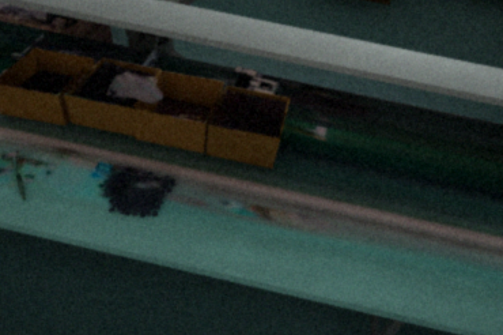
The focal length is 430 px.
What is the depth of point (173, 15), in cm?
174.2
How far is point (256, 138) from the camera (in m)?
1.79
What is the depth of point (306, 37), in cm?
174.9
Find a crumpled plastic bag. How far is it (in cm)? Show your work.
Pixel: (133, 83)
Endpoints: (111, 81), (161, 91)
Span in pixels = √((161 - 111)² + (91 - 81)²) = 51 px
Actual span ≈ 20.9 cm
Distance = focal length × actual span / span in pixels = 430 × 20.9 / 51 = 176.2 cm
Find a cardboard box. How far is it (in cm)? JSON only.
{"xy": [29, 97], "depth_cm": 183.4}
